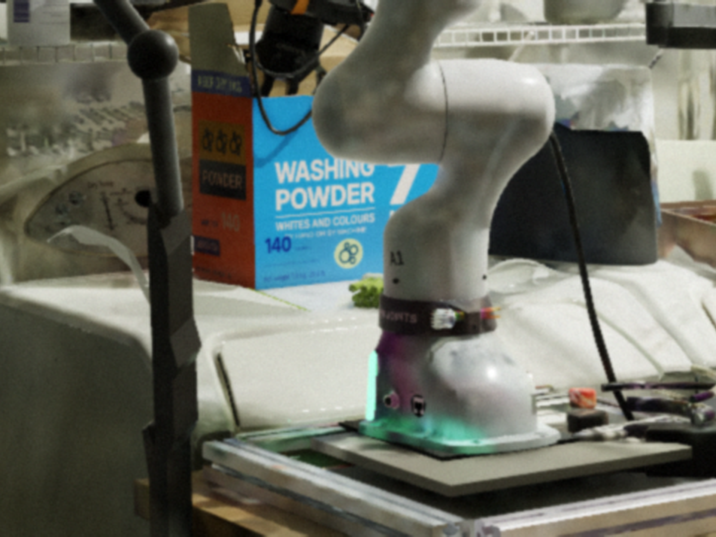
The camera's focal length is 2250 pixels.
In terms of distance to the camera, which is greater: the point at (482,61) or the point at (11,127)?
a. the point at (482,61)
b. the point at (11,127)
b
From the camera, how far is the point at (33,151)?
a. 1328 centimetres
b. 656 centimetres
c. 324 centimetres
c
Compute the norm of the vector from the point at (35,387) to the point at (654,212).
a. 84 centimetres
b. 360 centimetres
c. 174 centimetres
a
camera to the point at (600,76) distance pls
a. 290 centimetres
b. 149 centimetres
a
What's the distance from my viewpoint to the point at (654,212)?
a. 34 centimetres
b. 143 centimetres
c. 69 centimetres
d. 296 centimetres
d
From the camera, how far is the point at (14,293)?
a. 281 centimetres
b. 1885 centimetres
c. 530 centimetres
d. 999 centimetres
a
